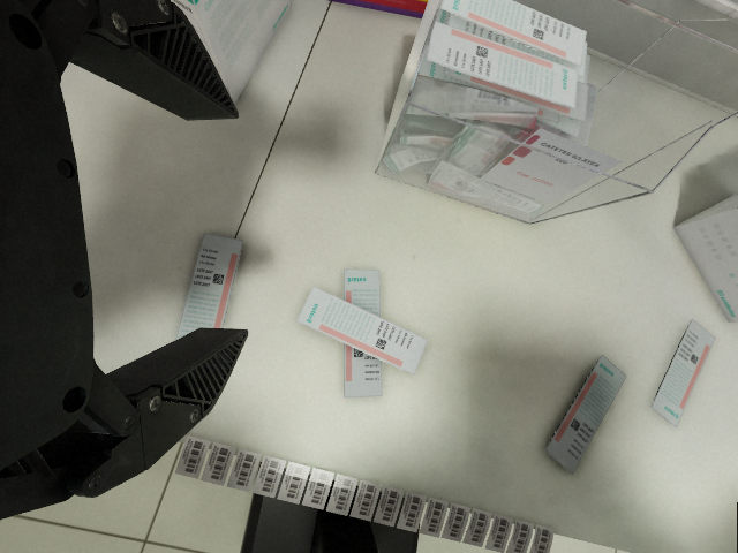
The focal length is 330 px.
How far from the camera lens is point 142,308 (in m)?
0.30

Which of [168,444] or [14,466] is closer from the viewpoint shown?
[14,466]

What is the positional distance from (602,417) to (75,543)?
1.66 metres

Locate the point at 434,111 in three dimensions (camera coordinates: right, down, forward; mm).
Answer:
(43, -110, 219)

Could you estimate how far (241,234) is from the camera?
329mm

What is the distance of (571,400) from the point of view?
355mm

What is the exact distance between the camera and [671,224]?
42.4cm

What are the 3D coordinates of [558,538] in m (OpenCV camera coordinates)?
(0.806, 1.115, 1.399)

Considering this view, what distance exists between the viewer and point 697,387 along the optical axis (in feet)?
1.26

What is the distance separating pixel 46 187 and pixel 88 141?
0.36 m

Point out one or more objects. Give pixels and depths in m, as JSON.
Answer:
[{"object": "flat rectangular medical packet", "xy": [374, 340], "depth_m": 0.315}, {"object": "barcode label", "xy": [414, 508], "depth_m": 0.307}]

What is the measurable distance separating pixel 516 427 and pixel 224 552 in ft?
4.51

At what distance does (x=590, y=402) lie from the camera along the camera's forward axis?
34.9cm

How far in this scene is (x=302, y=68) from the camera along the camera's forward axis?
376 mm

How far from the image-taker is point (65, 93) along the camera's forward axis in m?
0.33

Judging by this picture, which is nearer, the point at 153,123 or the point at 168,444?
the point at 168,444

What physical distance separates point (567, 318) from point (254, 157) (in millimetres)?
388

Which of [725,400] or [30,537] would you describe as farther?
[30,537]
